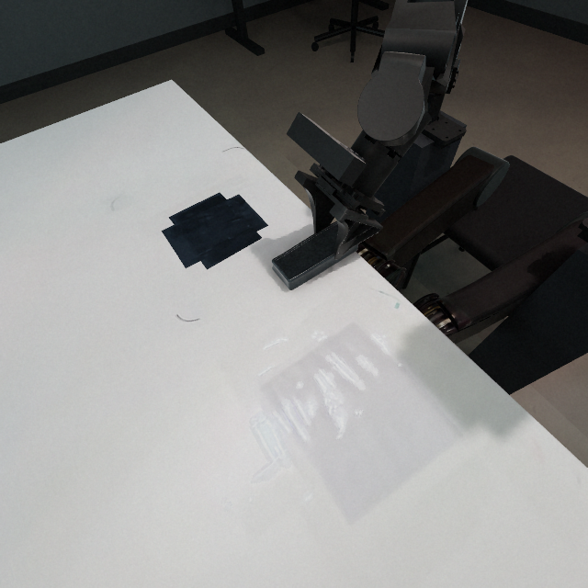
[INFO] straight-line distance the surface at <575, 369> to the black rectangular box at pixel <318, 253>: 1.181 m
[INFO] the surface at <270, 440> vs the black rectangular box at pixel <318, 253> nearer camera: The surface at <270, 440>
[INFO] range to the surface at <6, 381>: 0.420 m
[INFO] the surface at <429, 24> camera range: 0.310 m
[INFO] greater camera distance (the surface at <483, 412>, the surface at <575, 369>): The surface at <575, 369>
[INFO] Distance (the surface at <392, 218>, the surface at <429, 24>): 0.503 m
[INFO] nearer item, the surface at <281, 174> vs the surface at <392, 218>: The surface at <392, 218>
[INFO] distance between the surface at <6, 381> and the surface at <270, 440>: 0.359 m
